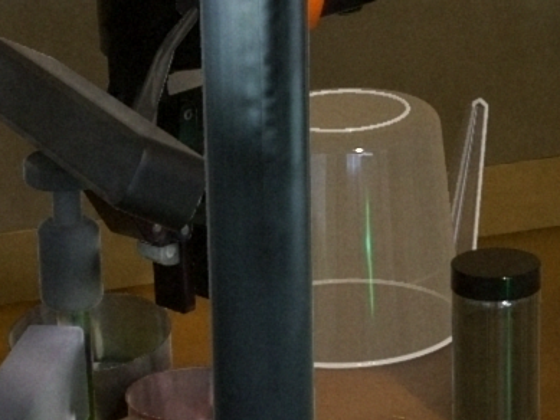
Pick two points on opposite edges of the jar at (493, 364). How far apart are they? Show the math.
Actual span ≈ 4.2 cm
Edges: (452, 365), (539, 364)
Span in pixels = √((539 - 452)² + (365 - 364)²) = 87 px
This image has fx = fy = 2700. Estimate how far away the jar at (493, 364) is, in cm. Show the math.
Distance from the camera = focal length × actual span / span in pixels = 2700 × 4.2 / 87 = 130.3 cm
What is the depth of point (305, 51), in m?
0.807
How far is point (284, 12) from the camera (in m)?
0.794
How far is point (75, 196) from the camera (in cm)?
109.3
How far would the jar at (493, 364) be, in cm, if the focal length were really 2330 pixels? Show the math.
Distance from the camera = focal length × actual span / span in pixels = 2330 × 4.2 / 87 = 112.5 cm
